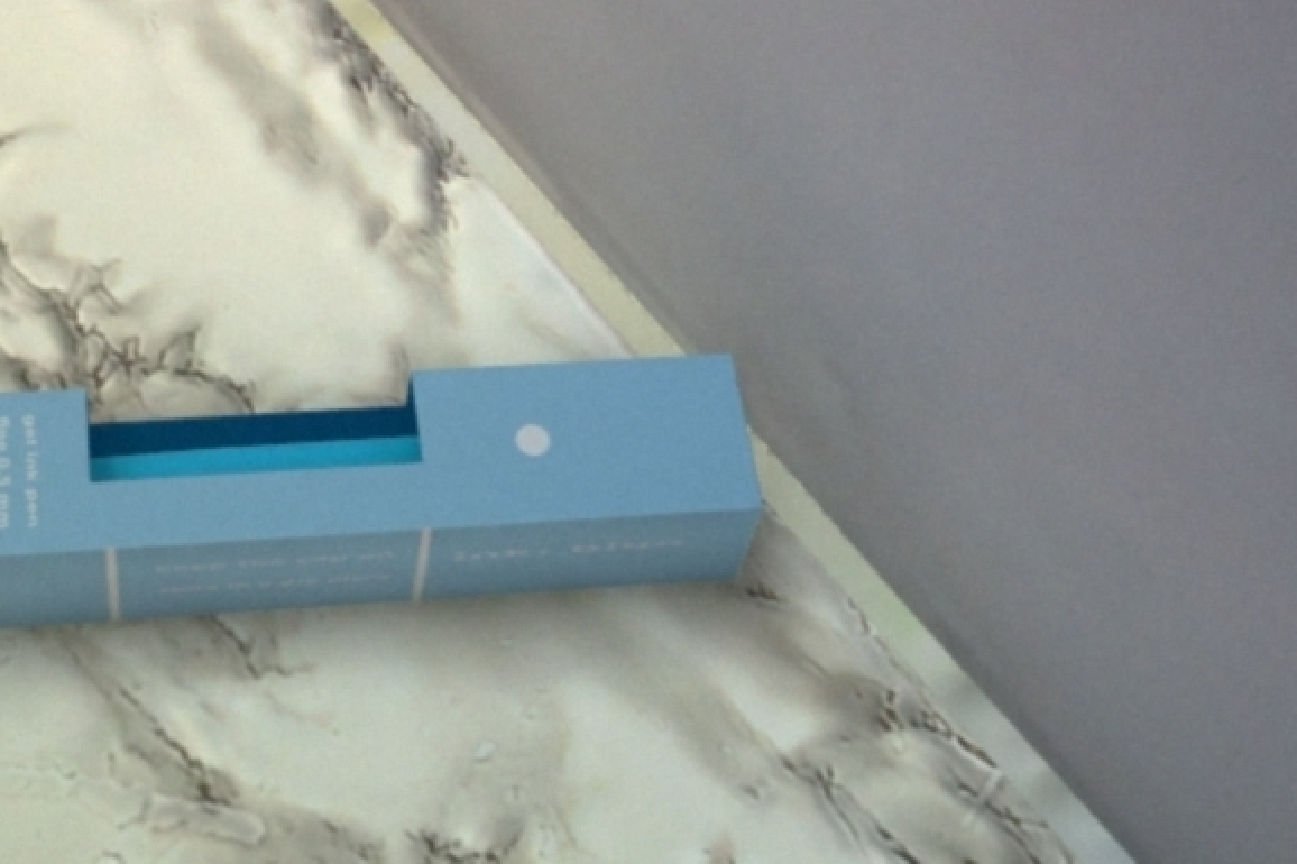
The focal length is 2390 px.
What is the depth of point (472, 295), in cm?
51.6
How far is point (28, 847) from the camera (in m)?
0.442
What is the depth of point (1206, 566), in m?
0.412
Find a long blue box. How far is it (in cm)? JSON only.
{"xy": [636, 434], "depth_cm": 46.3}
